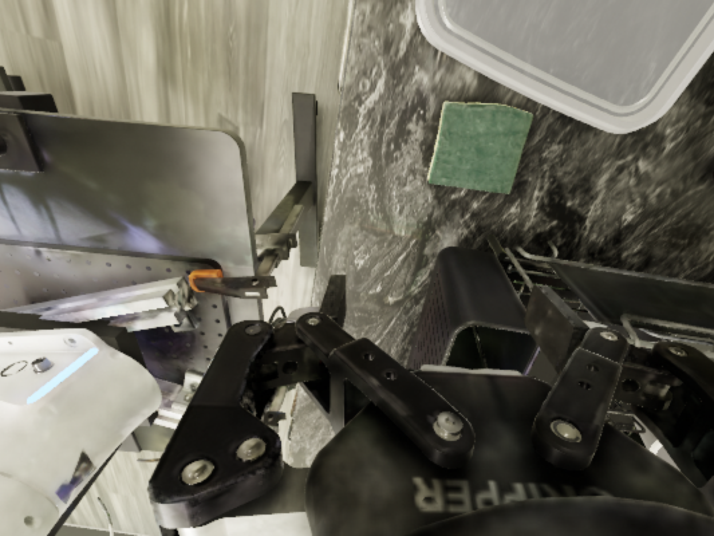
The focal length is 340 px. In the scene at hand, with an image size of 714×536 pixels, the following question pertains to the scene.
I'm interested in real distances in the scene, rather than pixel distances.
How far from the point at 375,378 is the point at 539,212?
321 mm

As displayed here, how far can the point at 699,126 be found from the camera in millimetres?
282

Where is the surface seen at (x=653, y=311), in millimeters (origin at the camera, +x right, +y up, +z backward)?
(212, -31, -229)

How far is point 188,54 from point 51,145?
2.883 feet

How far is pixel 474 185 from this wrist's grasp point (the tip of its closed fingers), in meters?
0.178

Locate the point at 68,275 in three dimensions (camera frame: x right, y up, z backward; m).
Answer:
(-0.372, -0.010, -0.460)

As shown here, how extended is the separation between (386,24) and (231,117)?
40.52 inches

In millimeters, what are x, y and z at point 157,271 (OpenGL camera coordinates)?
(-252, -4, -444)

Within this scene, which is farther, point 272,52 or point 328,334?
point 272,52

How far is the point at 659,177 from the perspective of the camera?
306 millimetres

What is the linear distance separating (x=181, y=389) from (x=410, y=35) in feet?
1.857

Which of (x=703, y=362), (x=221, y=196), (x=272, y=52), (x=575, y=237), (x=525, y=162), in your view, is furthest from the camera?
(x=272, y=52)

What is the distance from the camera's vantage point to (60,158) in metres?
0.395

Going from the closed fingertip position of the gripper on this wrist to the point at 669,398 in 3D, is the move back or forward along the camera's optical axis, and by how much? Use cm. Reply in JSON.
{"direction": "back", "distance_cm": 6.5}

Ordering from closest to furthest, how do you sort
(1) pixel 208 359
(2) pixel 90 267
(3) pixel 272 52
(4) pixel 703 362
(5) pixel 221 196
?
(4) pixel 703 362 < (5) pixel 221 196 < (2) pixel 90 267 < (1) pixel 208 359 < (3) pixel 272 52

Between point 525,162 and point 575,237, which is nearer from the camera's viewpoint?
point 525,162

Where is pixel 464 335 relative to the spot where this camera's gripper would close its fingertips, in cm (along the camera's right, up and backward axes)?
(7.0, -5.9, -16.5)

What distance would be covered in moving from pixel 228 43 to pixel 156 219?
0.890m

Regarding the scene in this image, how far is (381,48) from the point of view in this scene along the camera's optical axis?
27.9cm

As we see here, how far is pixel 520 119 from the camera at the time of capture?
10.91 inches

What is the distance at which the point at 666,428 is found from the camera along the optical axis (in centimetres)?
10.3

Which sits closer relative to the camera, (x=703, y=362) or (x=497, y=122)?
(x=703, y=362)

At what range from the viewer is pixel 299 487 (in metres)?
0.073

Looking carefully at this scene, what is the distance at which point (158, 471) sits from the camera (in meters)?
0.067

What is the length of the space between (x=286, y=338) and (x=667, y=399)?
12.8cm

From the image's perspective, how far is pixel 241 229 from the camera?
1.371ft

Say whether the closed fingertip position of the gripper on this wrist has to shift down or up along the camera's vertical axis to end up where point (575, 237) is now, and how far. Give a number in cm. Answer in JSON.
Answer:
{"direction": "up", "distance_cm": 4.1}
